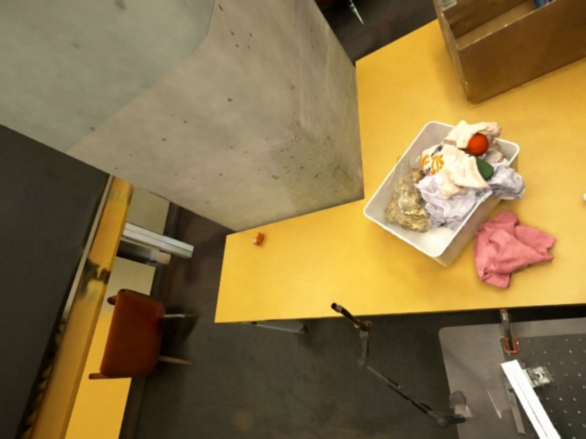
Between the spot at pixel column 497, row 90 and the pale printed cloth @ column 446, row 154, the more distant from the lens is the spot at pixel column 497, row 90.
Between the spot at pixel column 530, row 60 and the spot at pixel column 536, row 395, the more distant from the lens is the spot at pixel column 530, row 60.
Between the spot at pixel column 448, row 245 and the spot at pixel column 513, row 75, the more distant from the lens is the spot at pixel column 513, row 75.
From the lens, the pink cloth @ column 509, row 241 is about 33.6 in away.
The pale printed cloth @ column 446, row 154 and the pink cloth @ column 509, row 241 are 11.7 in apart.
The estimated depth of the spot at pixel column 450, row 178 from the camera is 35.1 in.
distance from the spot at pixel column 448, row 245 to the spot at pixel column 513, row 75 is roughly 25.1 in
